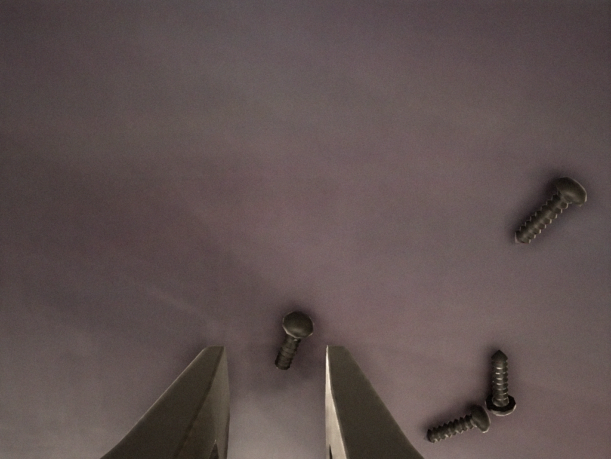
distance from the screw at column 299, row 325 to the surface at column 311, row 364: 14 mm
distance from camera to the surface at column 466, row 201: 99 mm
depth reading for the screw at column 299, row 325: 104 mm
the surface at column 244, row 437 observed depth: 124 mm
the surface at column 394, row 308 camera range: 109 mm
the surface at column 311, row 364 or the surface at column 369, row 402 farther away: The surface at column 311, row 364
